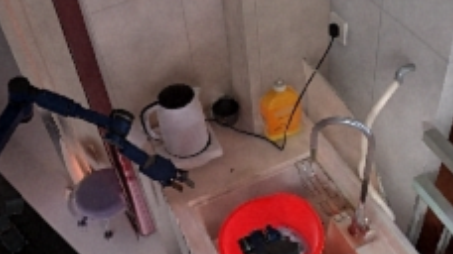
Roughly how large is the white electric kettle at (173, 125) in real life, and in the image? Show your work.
True size ≈ 25.0 cm
Endpoints: (166, 86), (179, 156)
Size in pixels = √((179 - 166)² + (156 - 86)²) = 71 px
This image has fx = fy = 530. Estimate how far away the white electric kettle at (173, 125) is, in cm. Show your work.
Distance = focal length · true size / size in pixels = 530 · 25.0 / 71 = 186.6 cm
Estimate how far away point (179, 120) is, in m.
1.706
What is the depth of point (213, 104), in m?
1.977
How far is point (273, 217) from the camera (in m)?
1.893
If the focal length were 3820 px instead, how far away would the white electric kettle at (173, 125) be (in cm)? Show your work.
Distance = focal length · true size / size in pixels = 3820 · 25.0 / 71 = 1345.1 cm
